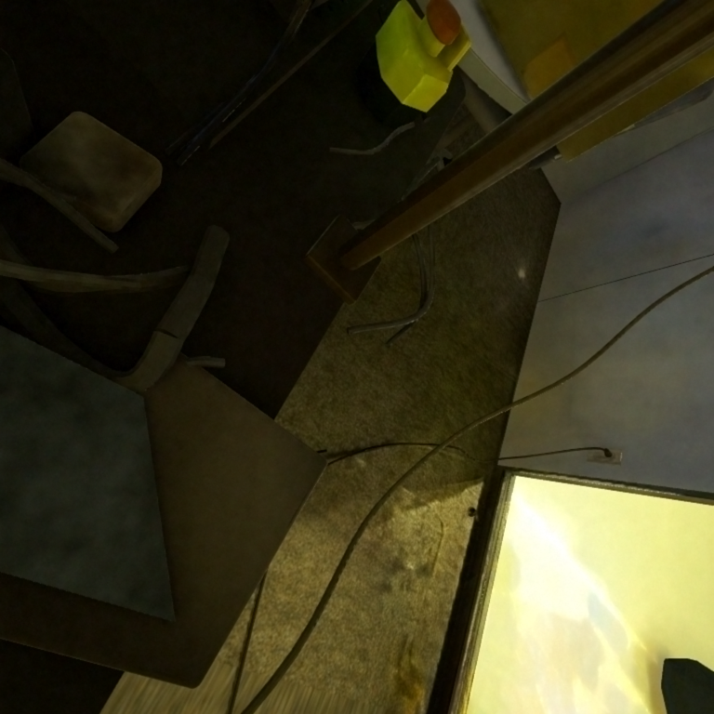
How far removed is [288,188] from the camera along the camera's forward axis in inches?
10.47

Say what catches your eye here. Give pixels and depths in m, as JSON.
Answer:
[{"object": "stop button", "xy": [389, 85], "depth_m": 0.312}]

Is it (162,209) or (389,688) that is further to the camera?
(389,688)

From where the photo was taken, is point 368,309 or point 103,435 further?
point 368,309

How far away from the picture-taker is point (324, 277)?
0.27m

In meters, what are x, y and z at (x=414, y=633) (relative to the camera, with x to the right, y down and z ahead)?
(0.209, 1.011, 1.187)

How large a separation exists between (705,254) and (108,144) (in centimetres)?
231.4

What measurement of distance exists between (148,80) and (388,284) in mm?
1205

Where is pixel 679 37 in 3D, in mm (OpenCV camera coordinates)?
(111, -110, 111)

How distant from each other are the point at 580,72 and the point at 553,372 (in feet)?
6.20

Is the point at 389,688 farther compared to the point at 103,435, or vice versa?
the point at 389,688

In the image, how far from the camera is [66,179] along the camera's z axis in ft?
0.53

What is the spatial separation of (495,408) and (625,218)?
1.58 metres

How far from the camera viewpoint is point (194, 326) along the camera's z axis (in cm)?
20.8

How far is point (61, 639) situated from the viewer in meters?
0.14

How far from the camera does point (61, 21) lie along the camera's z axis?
18.9cm

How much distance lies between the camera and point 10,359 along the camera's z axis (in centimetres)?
13.6

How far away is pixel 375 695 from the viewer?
1058 mm
